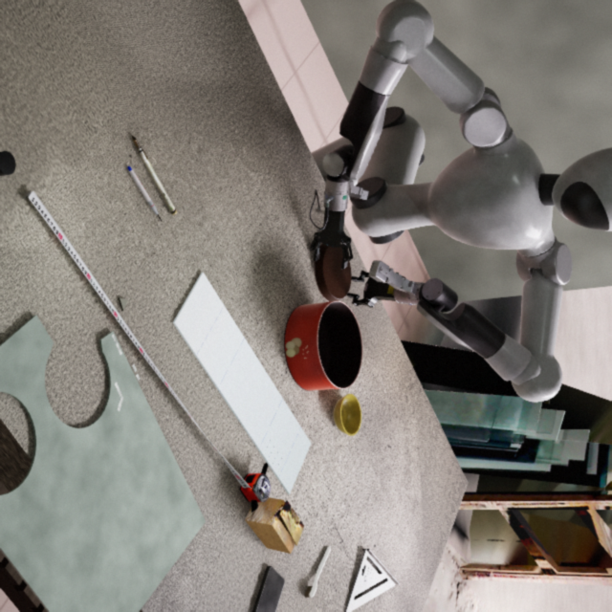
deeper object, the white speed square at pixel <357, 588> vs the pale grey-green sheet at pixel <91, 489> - The white speed square.
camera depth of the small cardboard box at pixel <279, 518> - 2.63 meters.
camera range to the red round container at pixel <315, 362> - 2.73 meters.
